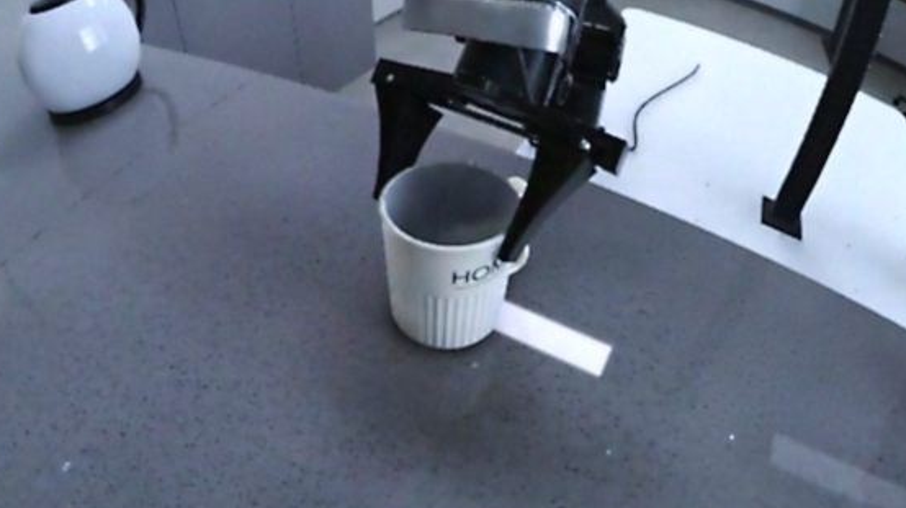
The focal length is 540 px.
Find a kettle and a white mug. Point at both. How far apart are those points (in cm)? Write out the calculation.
Kettle: pixel (67, 40), depth ≈ 51.3 cm
White mug: pixel (450, 280), depth ≈ 29.4 cm
Gap across the image ≈ 49.8 cm
Depth gap = 51.3 - 29.4 = 21.9 cm
Distance = sqrt(gap across the image^2 + depth gap^2) = sqrt(49.8^2 + 21.9^2) = 54.4 cm
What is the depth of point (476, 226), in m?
0.358
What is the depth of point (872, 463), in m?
0.252
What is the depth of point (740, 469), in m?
0.270
